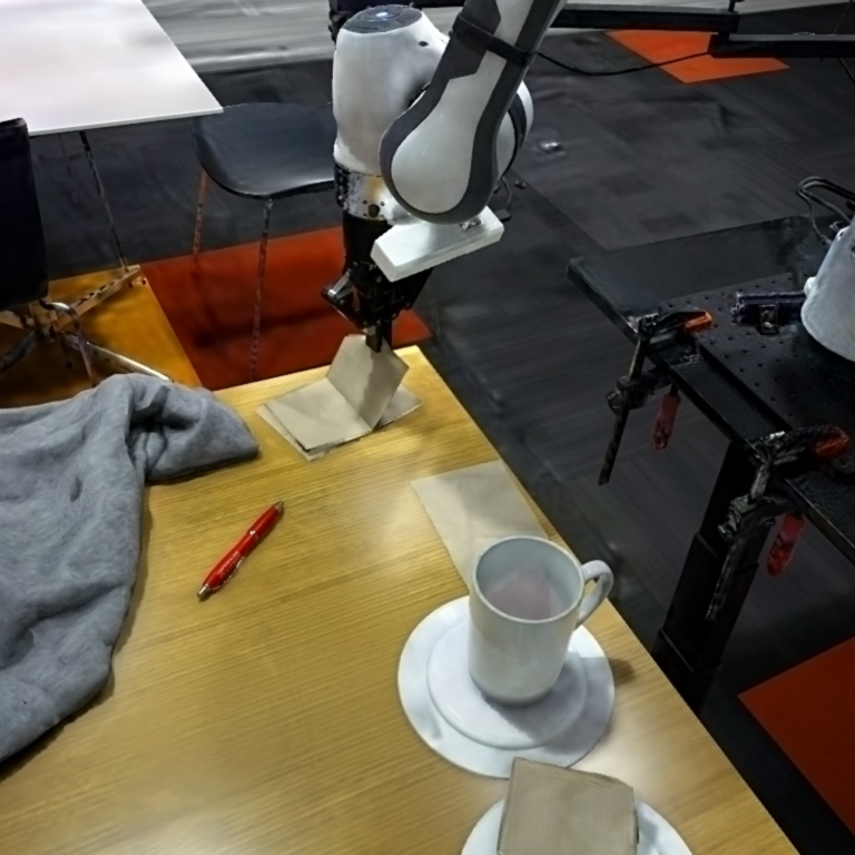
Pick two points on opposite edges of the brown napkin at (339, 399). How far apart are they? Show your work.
True size ≈ 14.4 cm
Endpoints: (294, 436), (396, 353)
Size in the image = √((396 - 294)² + (436 - 353)²) = 132 px
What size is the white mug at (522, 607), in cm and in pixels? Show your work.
True size ≈ 14.0 cm
Endpoints: (476, 686), (560, 546)
Size in the image = √((560 - 476)² + (686 - 546)²) = 163 px
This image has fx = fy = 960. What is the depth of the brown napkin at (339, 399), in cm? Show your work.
Depth = focal length × true size / size in the image = 960 × 14.4 / 132 = 104.7 cm
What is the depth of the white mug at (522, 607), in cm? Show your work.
Depth = focal length × true size / size in the image = 960 × 14.0 / 163 = 82.5 cm
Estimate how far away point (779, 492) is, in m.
0.949
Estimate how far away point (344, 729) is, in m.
0.790
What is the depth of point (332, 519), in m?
0.964
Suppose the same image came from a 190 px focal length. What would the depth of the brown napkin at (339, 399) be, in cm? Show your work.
Depth = focal length × true size / size in the image = 190 × 14.4 / 132 = 20.7 cm
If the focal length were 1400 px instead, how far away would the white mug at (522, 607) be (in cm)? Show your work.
Depth = focal length × true size / size in the image = 1400 × 14.0 / 163 = 120.2 cm
